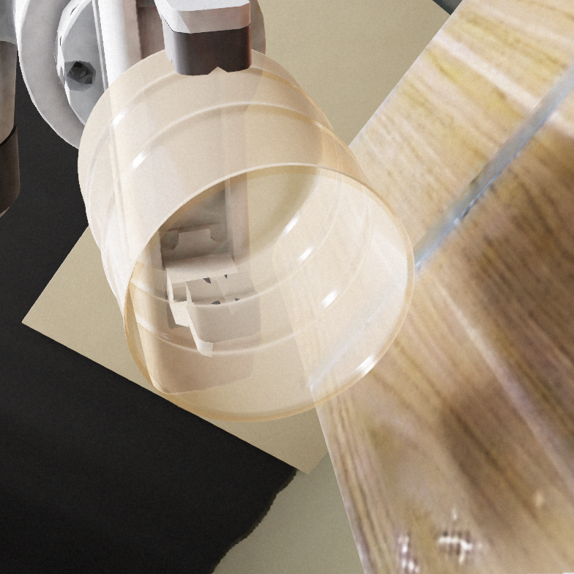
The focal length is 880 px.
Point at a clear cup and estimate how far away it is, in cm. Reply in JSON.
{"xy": [315, 280], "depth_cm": 22.4}
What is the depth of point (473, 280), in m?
0.466
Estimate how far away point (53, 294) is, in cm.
194.8
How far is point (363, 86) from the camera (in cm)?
184.8
